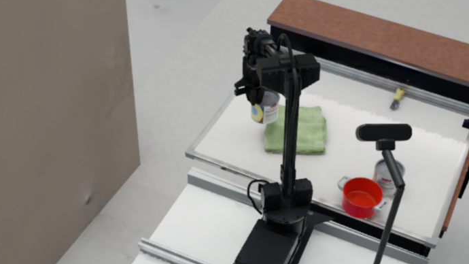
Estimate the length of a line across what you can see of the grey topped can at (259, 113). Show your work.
Real size: about 6.4 cm
Opposite edges: (250, 115), (277, 112)
Size in the image = sqrt((277 - 250)^2 + (115 - 112)^2) = 27 px
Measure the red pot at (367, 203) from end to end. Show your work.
Real size: about 9.1 cm
Opposite edges: (341, 204), (379, 185)
Size in the image = sqrt((379 - 341)^2 + (204 - 185)^2) = 42 px
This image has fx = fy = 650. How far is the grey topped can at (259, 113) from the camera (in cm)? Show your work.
Depth = focal length * real size / size in the image = 650 * 6.4 / 27 = 154.1 cm
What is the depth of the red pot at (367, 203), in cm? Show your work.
Depth = focal length * real size / size in the image = 650 * 9.1 / 42 = 140.8 cm
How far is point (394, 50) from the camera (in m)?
1.687
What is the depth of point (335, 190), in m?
1.485
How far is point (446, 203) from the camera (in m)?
1.473
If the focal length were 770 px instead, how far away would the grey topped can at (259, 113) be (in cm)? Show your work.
Depth = focal length * real size / size in the image = 770 * 6.4 / 27 = 182.5 cm
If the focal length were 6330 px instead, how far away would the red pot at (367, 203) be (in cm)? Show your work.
Depth = focal length * real size / size in the image = 6330 * 9.1 / 42 = 1371.5 cm
